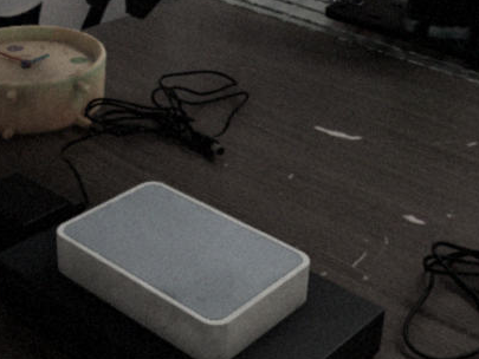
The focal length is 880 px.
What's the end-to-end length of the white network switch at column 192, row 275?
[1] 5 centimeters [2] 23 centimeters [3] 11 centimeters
[3]

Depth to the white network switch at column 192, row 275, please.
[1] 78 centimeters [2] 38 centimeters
[2]

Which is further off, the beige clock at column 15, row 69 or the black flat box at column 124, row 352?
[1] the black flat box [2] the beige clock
[2]

